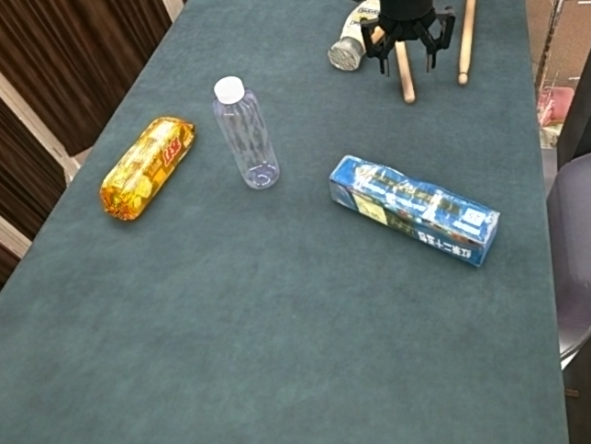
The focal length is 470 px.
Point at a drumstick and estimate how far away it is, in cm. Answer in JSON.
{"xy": [462, 69], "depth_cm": 76.9}
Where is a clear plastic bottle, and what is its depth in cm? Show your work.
Location: (250, 120)
Edge pixels: (228, 146), (267, 132)
Size in pixels = sqrt((267 - 228)^2 + (146 - 132)^2) = 41 px
True size ≈ 5.5 cm
Depth = focal length * true size / size in pixels = 470 * 5.5 / 41 = 63.0 cm
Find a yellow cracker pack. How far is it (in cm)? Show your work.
Location: (165, 132)
Edge pixels: (110, 213), (180, 119)
Size in pixels = sqrt((180 - 110)^2 + (213 - 119)^2) = 117 px
True size ≈ 18.3 cm
Depth = focal length * true size / size in pixels = 470 * 18.3 / 117 = 73.5 cm
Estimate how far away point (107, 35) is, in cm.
131.4
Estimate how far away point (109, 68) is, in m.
1.377
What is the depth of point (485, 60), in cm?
79.4
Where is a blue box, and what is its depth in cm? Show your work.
Location: (410, 210)
Edge pixels: (334, 170), (491, 241)
Size in pixels = sqrt((491 - 334)^2 + (241 - 170)^2) = 172 px
True size ≈ 21.1 cm
Depth = focal length * true size / size in pixels = 470 * 21.1 / 172 = 57.7 cm
